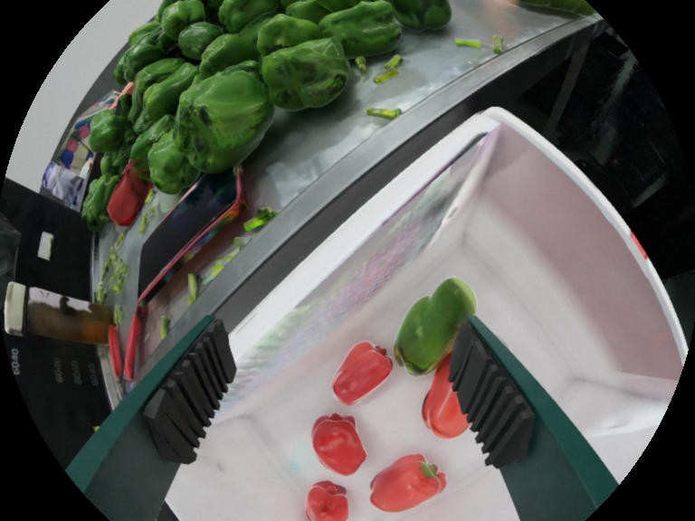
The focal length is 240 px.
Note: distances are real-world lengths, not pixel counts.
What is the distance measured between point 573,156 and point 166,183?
1543 mm

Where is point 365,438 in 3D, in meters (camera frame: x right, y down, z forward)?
(0.026, 0.265, 0.295)

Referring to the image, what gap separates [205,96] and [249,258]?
0.464 feet

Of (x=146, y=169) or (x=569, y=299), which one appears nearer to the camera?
(x=569, y=299)

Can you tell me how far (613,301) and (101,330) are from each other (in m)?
0.604

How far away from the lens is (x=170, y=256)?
18.0 cm

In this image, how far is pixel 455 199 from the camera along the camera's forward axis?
18.2 cm

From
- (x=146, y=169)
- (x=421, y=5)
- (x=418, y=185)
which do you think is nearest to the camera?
(x=418, y=185)

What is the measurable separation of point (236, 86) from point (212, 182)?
9.2 cm

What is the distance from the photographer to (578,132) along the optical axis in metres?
0.739

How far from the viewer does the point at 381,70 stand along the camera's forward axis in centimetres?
19.6

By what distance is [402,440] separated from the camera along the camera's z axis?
279 mm

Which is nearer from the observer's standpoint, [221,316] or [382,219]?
[382,219]

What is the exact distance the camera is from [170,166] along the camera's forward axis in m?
0.199

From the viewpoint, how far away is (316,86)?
160 millimetres

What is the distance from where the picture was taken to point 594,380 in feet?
0.580

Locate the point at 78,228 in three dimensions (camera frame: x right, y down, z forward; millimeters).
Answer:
(-645, -77, 318)
